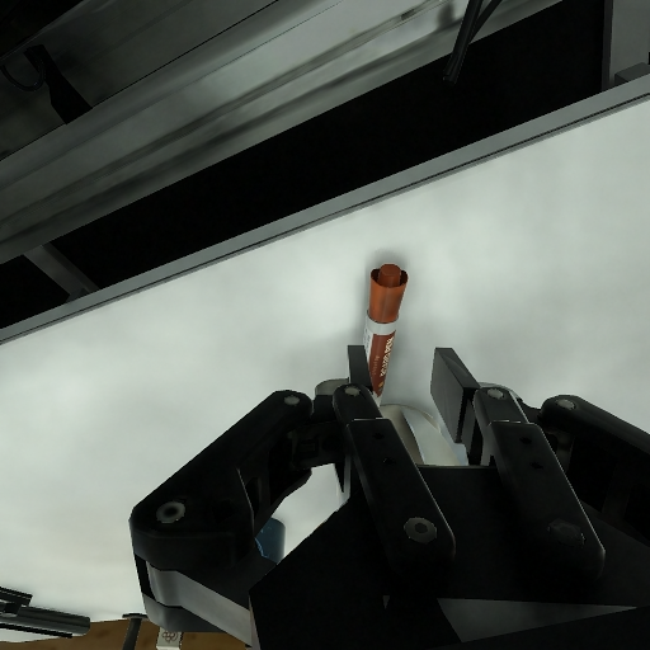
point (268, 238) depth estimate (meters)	0.200
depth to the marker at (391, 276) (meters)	0.201
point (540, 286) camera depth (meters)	0.221
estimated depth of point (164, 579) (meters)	0.079
